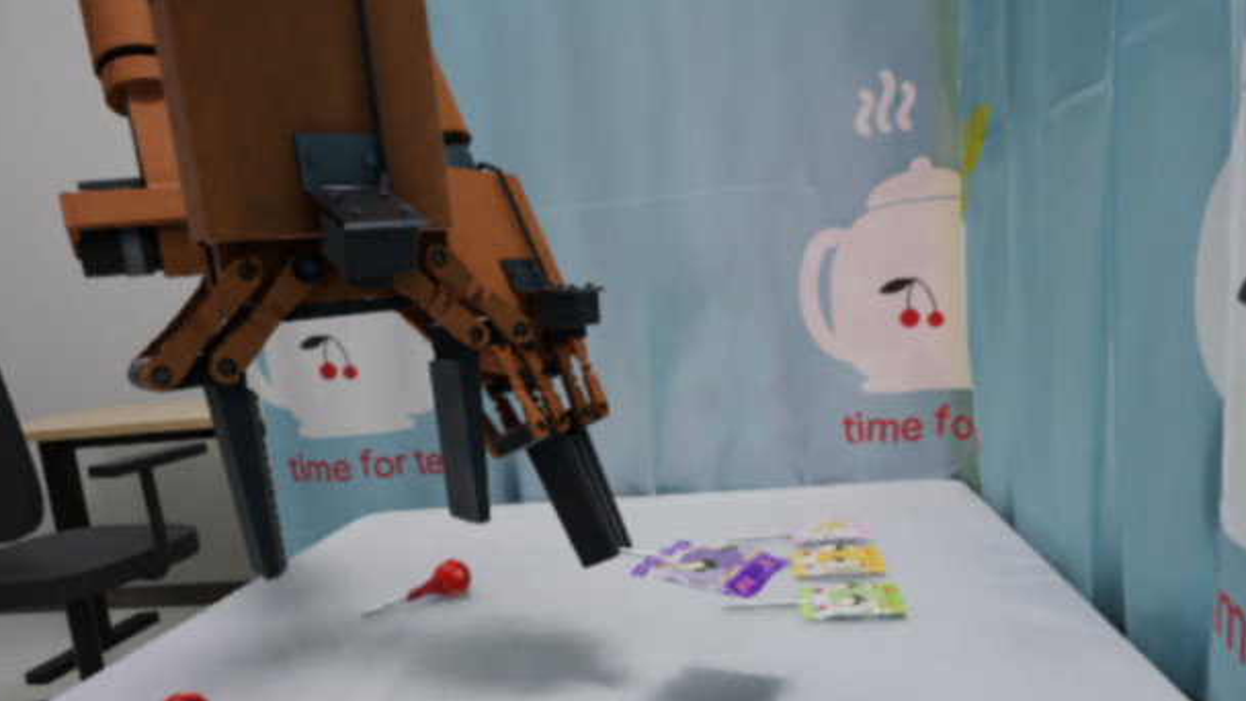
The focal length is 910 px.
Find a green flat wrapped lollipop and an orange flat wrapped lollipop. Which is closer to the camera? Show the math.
Green flat wrapped lollipop: at (843, 599), depth ≈ 54.3 cm
Orange flat wrapped lollipop: at (814, 558), depth ≈ 63.3 cm
Comparison: 54.3 < 63.3
Answer: green flat wrapped lollipop
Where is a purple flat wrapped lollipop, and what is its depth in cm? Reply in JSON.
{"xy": [681, 564], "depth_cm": 42.9}
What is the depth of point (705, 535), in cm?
73.8
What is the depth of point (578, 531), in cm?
45.5
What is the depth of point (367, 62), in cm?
29.6
